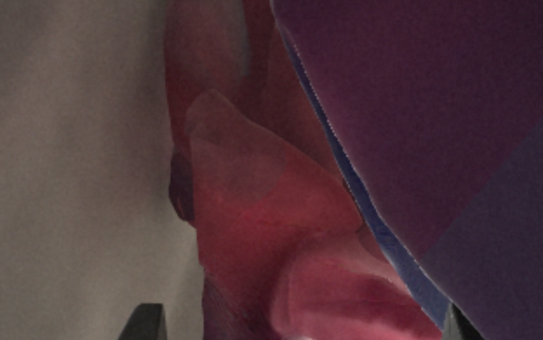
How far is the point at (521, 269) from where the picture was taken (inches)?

Around 4.0 in.

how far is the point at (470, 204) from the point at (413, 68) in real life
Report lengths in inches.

Around 0.8 in.

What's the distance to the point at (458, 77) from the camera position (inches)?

Around 4.5 in.

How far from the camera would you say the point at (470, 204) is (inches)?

Around 4.2 in.

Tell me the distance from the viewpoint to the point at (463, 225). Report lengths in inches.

Around 4.2 in.

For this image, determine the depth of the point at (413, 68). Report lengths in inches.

Around 4.7 in.

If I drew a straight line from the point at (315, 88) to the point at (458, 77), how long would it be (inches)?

Around 1.0 in.

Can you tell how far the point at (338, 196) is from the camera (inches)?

Around 8.9 in.

